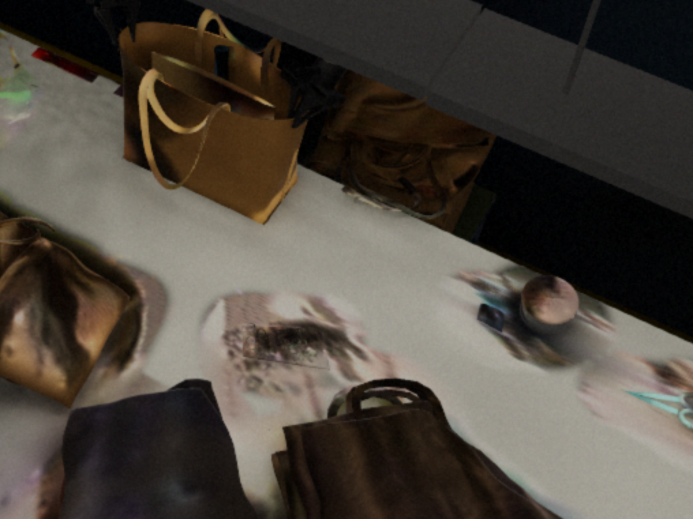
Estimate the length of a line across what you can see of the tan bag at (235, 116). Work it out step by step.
Real size: about 37.8 cm
Edges: (122, 75), (301, 141)
Size in pixels = sqrt((301 - 122)^2 + (141 - 75)^2) = 191 px
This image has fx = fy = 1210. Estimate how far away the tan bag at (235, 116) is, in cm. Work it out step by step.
Distance = focal length * real size / size in pixels = 1210 * 37.8 / 191 = 239.5 cm
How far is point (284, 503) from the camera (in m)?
2.059
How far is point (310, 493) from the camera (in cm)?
196.4
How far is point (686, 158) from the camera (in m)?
1.369
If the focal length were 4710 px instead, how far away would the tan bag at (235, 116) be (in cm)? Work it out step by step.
Distance = focal length * real size / size in pixels = 4710 * 37.8 / 191 = 932.1 cm
